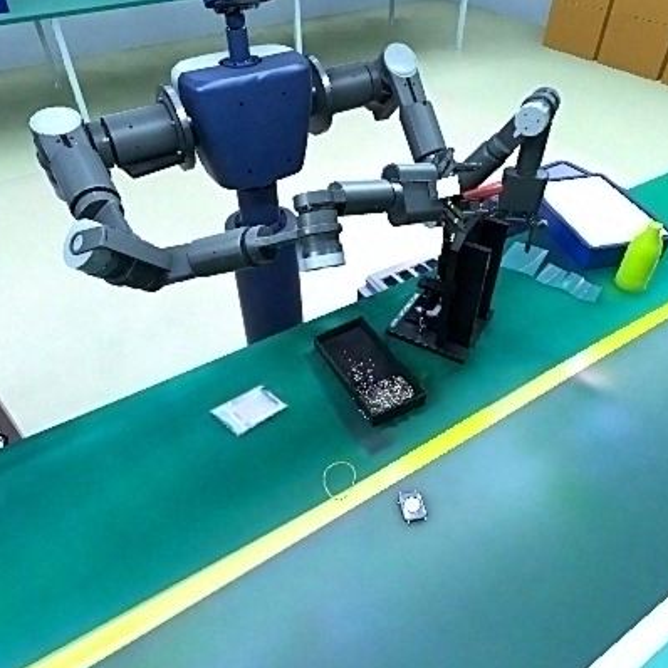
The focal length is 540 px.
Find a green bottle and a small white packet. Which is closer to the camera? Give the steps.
Green bottle: at (650, 242), depth: about 115.8 cm
Small white packet: at (232, 413), depth: about 98.8 cm
Depths: 98.8 < 115.8
Closer: small white packet
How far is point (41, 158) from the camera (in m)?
1.03
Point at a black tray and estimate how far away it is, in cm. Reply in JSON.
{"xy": [356, 333], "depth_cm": 114.8}
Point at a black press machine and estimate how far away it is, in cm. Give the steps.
Location: (475, 279)
Edges: (423, 349), (499, 219)
Span in pixels = sqrt((499 - 423)^2 + (349 - 219)^2) = 151 px
True span: about 28.9 cm
Distance = focal length * true span / span in pixels = 540 * 28.9 / 151 = 103.4 cm
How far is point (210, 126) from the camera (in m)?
1.10
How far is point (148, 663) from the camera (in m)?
0.70
